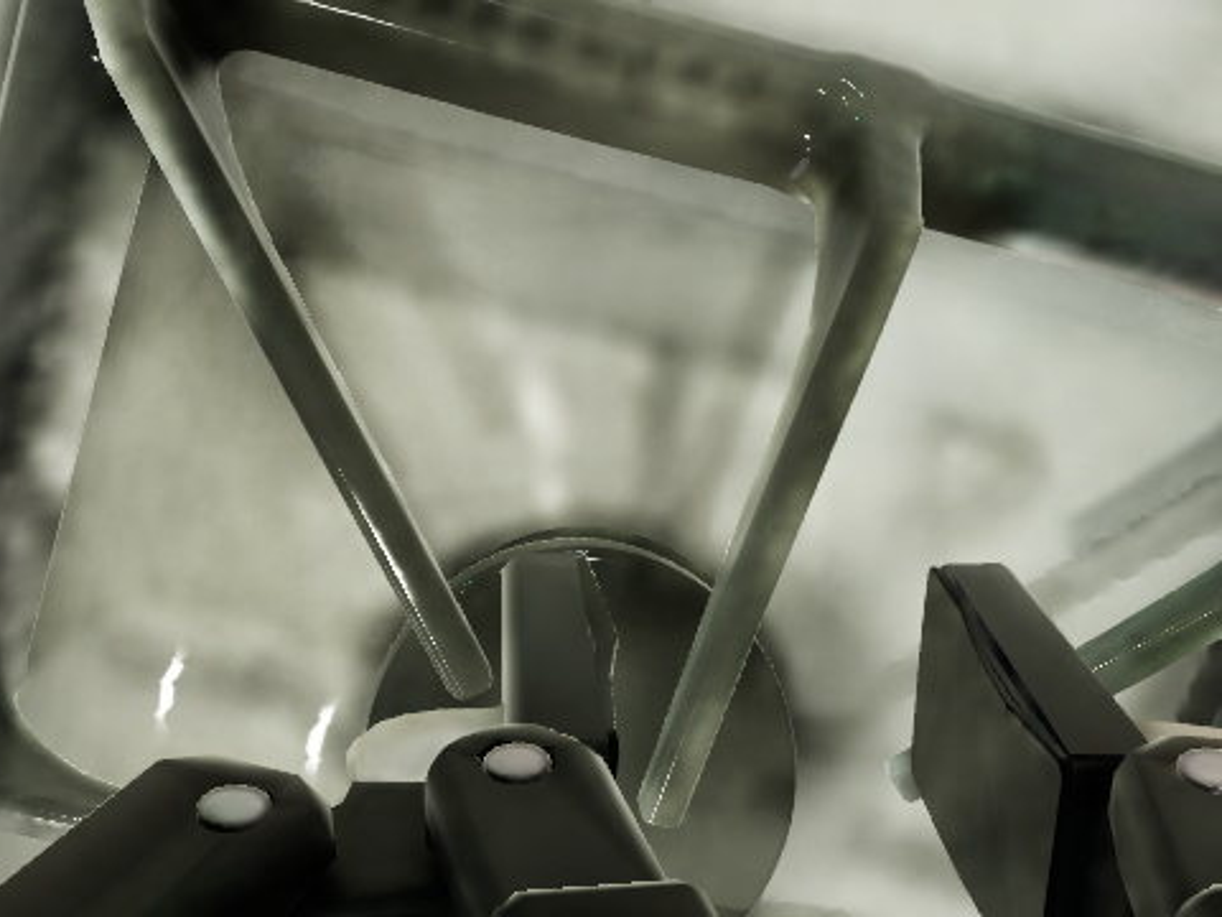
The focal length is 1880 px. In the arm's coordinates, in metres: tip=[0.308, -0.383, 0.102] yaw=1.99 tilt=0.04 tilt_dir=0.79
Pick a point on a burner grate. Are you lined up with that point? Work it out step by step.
Burner grate: at (156, 82)
Spot straight below the gripper: (612, 266)
Gap right in the image ≈ -0.063 m
Gap up in the image ≈ 0.037 m
Image right, in the arm's axes = (cos(yaw), sin(yaw)) = (cos(1.99), sin(1.99)) = (-0.407, 0.913)
Image up, in the arm's axes = (-sin(yaw), cos(yaw)) = (-0.913, -0.407)
Move = gap right · image right + gap up · image up = -0.063 · (-0.407, 0.913) + 0.037 · (-0.913, -0.407) = (-0.008, -0.073) m
New position = tip + move = (0.308, -0.383) + (-0.008, -0.073) = (0.300, -0.456) m
Distance to move = √((-0.008)² + (-0.073)²) = 0.073 m
Lined up (within 0.02 m)? 0.073 ≥ 0.02, so no
